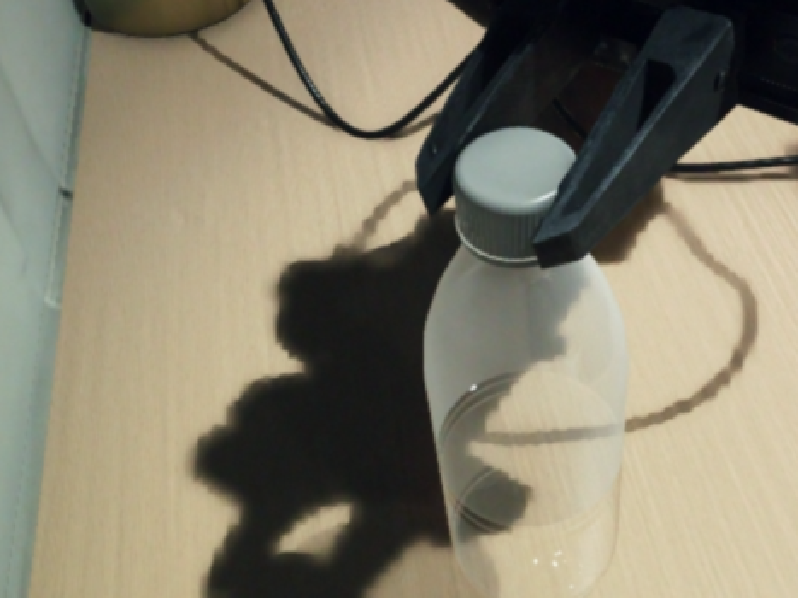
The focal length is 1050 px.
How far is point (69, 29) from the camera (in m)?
0.646
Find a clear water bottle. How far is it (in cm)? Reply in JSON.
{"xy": [513, 373], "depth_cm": 26.3}
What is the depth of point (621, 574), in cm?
40.2
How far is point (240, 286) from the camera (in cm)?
51.6
